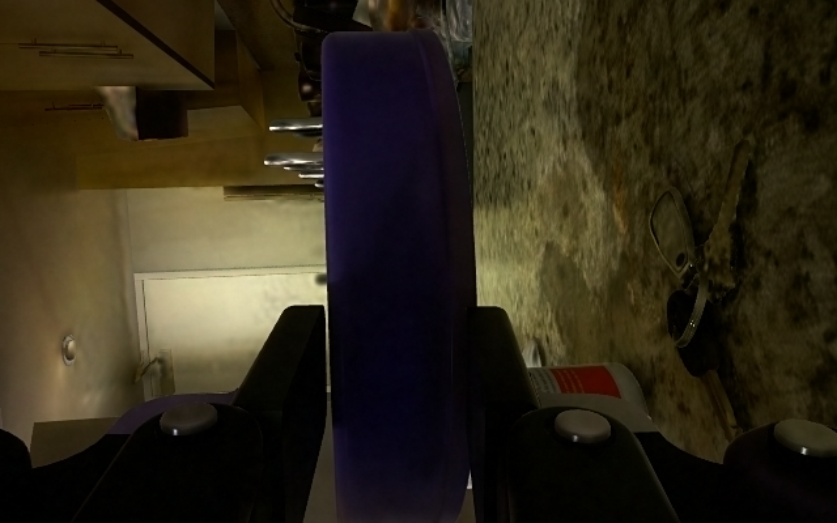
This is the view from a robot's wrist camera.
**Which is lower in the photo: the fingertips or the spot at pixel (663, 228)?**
In the photo, the fingertips appear lower than the spot at pixel (663, 228).

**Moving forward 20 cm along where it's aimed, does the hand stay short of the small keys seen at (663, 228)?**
Nope.

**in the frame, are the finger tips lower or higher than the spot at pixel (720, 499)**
The finger tips are higher in the frame.

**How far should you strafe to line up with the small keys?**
Roughly 9.9 cm right.

